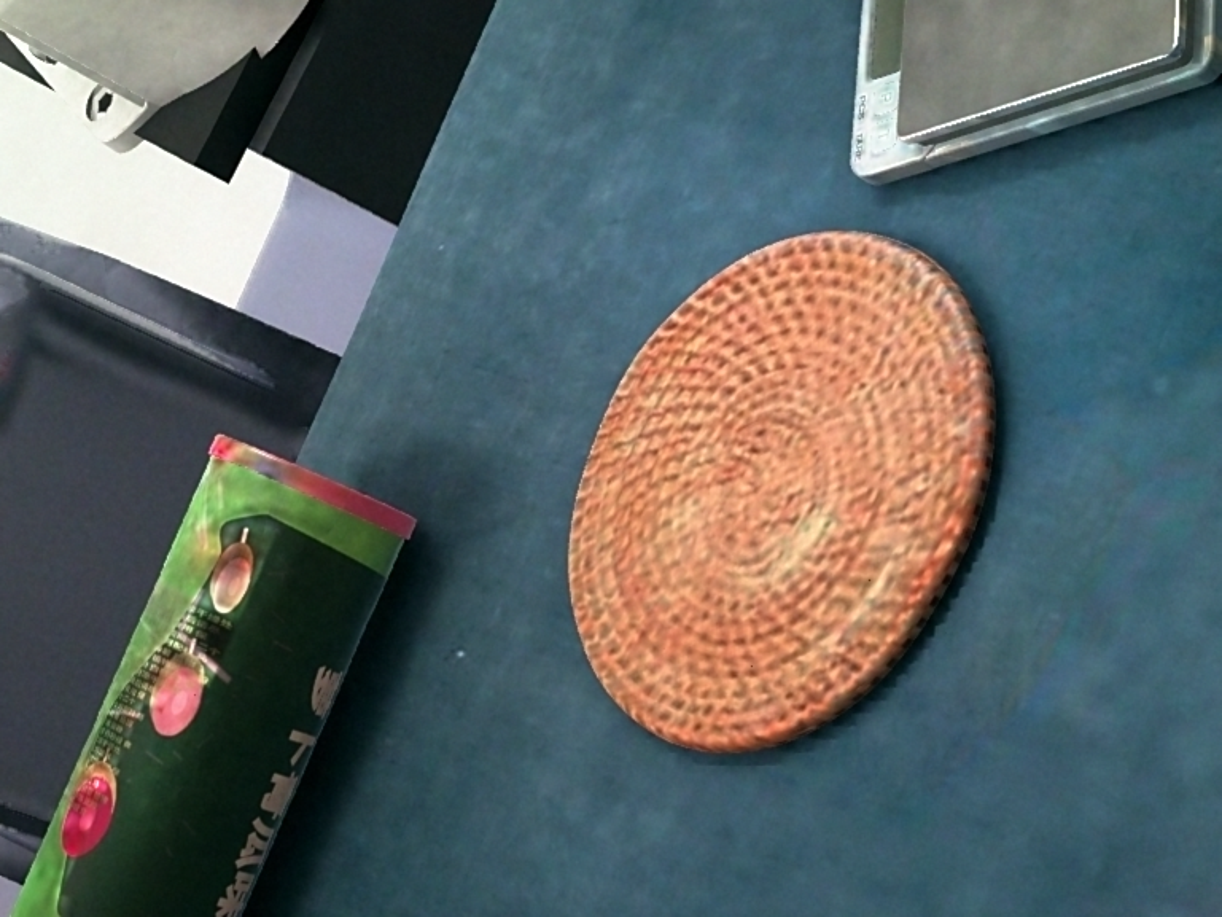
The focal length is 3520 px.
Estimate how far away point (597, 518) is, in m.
1.073
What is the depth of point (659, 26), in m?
1.144
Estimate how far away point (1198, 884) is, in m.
0.883
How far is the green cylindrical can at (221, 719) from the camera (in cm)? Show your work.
Physical size ≈ 6.6 cm
Edges: (116, 674), (309, 757)
Size in pixels = √((309 - 116)² + (757 - 674)²) = 210 px
Distance = focal length × physical size / size in pixels = 3520 × 6.6 / 210 = 110.6 cm
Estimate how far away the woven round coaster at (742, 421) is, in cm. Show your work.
Physical size ≈ 15.9 cm
Edges: (658, 735), (904, 243)
Size in pixels = √((904 - 658)² + (735 - 243)²) = 550 px
Distance = focal length × physical size / size in pixels = 3520 × 15.9 / 550 = 101.8 cm
